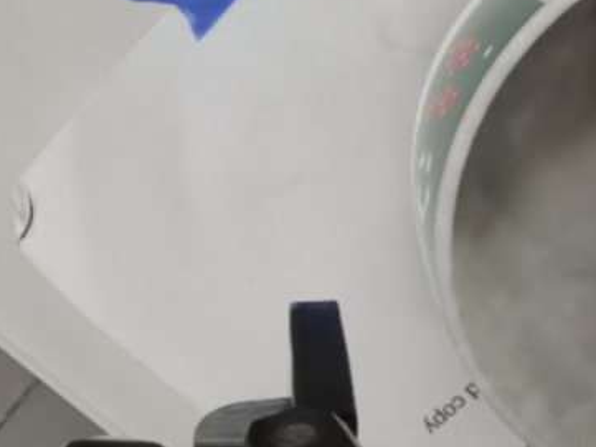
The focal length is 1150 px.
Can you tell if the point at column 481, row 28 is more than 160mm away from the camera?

yes

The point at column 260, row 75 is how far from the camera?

about 298mm

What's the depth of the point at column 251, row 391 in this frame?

about 327mm

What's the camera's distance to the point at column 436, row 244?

about 218mm

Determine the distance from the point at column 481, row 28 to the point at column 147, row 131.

about 106mm

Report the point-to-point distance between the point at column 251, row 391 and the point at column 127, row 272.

about 50mm

